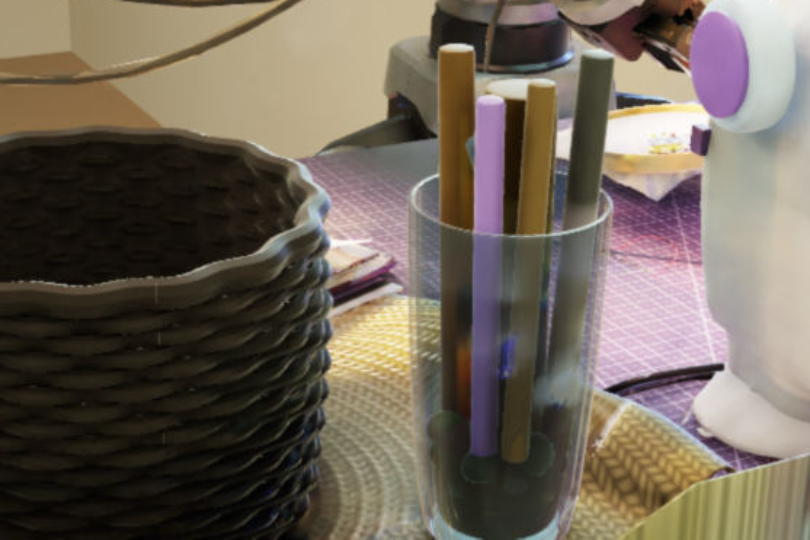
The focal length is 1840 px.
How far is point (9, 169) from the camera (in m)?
0.68
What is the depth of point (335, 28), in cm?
262.9
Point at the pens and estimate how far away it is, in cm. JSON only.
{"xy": [477, 150], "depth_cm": 56.2}
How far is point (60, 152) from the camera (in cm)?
68.0
